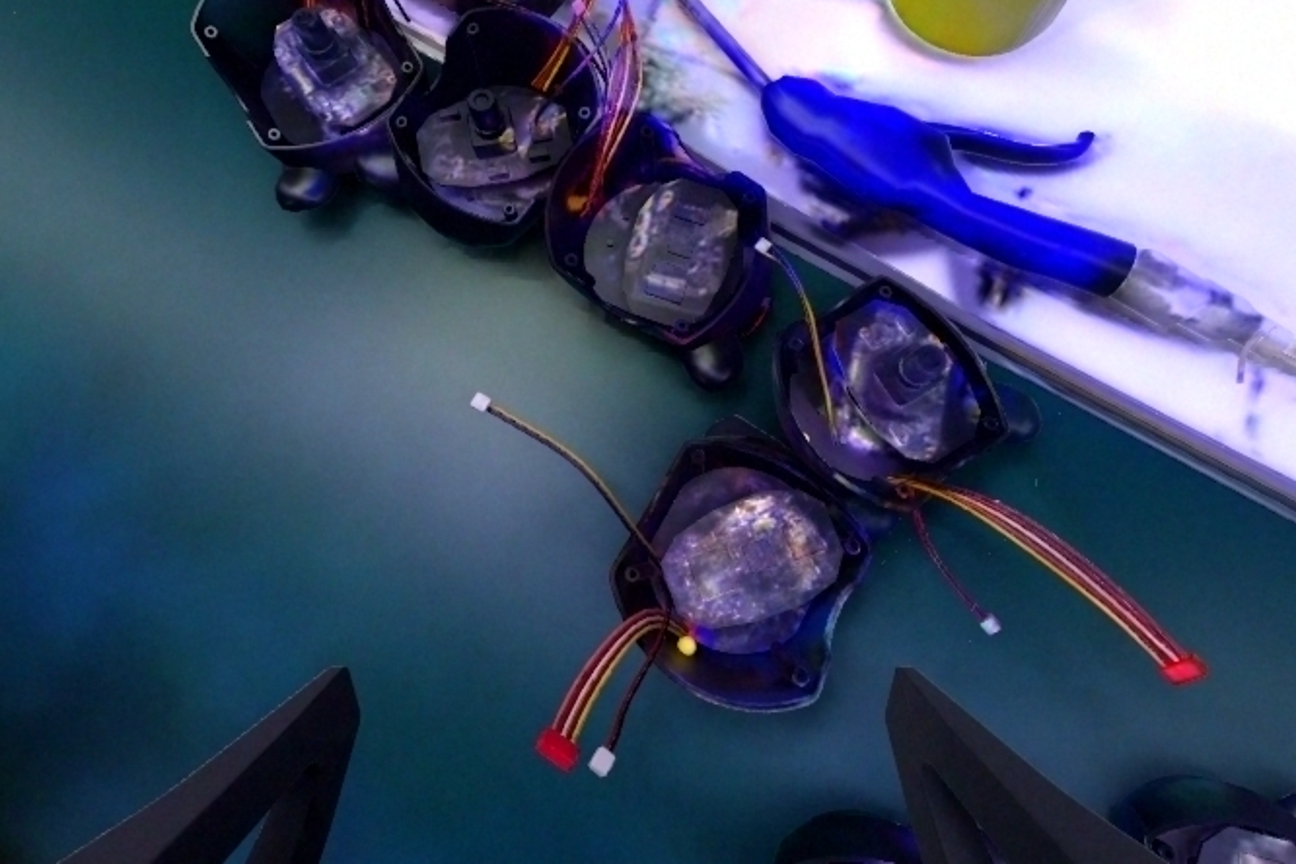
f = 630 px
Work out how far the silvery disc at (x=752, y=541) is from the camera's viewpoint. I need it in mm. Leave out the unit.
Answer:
226
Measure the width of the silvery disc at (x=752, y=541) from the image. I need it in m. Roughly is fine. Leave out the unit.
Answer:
0.04
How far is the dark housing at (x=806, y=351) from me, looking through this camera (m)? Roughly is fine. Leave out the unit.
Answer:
0.26
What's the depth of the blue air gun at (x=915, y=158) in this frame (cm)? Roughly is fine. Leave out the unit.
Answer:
26
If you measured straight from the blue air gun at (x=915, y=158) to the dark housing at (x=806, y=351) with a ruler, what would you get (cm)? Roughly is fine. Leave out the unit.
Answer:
9
